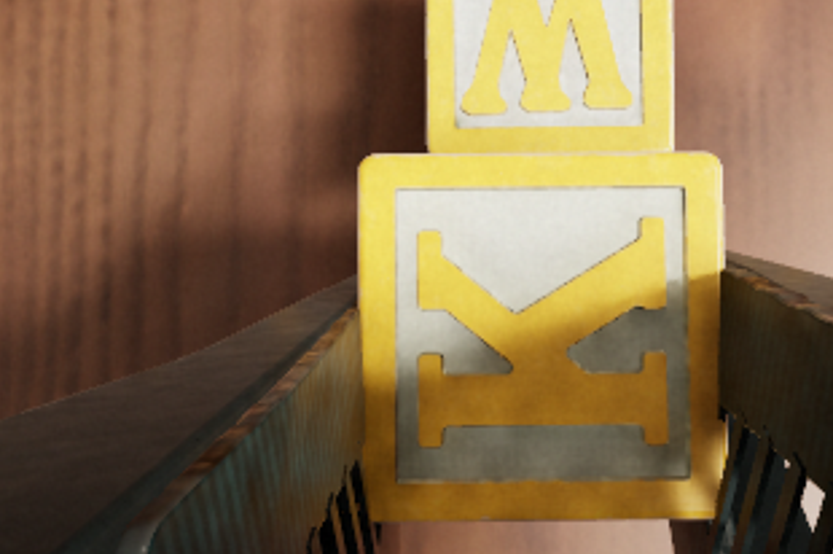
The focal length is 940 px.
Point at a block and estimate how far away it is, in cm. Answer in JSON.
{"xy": [581, 270], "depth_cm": 7.6}
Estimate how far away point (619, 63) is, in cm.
11.3
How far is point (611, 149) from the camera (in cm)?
11.2
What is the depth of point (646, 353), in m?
0.075
